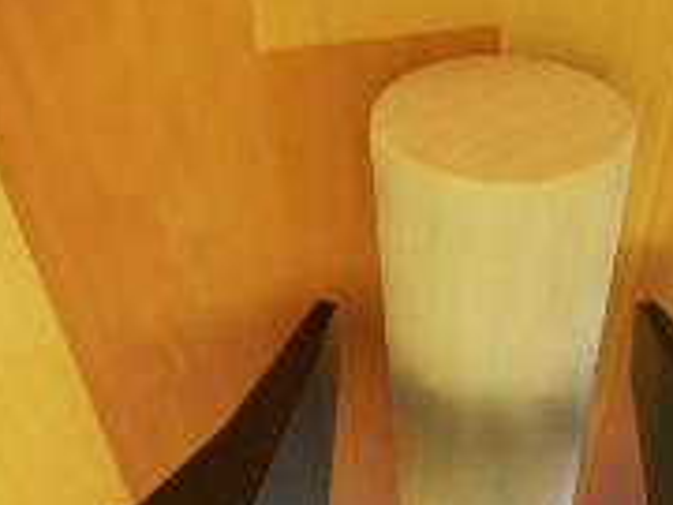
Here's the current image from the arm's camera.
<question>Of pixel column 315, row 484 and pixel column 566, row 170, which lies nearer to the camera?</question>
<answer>pixel column 566, row 170</answer>
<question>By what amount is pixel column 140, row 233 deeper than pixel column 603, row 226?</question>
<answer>23 millimetres</answer>
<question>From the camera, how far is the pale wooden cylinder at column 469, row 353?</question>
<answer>78 millimetres</answer>
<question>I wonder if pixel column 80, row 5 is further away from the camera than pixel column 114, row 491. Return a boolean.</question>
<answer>false</answer>
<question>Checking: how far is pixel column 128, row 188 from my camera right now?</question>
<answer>88 millimetres</answer>
